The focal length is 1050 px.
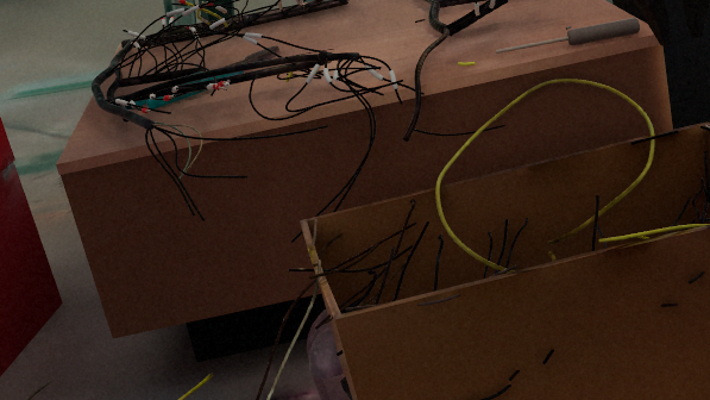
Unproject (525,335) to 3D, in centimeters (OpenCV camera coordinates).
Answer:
(12.7, 10.1, 78.9)

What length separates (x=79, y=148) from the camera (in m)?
1.121

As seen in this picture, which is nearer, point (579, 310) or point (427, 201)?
point (579, 310)

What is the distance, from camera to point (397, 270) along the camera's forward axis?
93.5 cm

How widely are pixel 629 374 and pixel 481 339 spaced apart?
0.126 metres

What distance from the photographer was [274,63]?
112.1 centimetres

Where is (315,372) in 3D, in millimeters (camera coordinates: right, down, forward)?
(-39, 169, 1034)

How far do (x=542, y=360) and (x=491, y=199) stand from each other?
0.203 metres

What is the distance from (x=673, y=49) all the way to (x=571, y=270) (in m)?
0.856

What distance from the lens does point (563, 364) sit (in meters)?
0.805

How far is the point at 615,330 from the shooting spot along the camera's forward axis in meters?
0.800

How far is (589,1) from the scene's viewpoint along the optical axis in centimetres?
127.9

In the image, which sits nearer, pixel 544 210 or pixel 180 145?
pixel 544 210

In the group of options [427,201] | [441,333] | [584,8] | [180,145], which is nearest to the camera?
[441,333]

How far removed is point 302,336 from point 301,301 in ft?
0.150

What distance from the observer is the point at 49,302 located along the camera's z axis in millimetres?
1458

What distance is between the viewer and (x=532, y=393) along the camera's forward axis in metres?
0.810
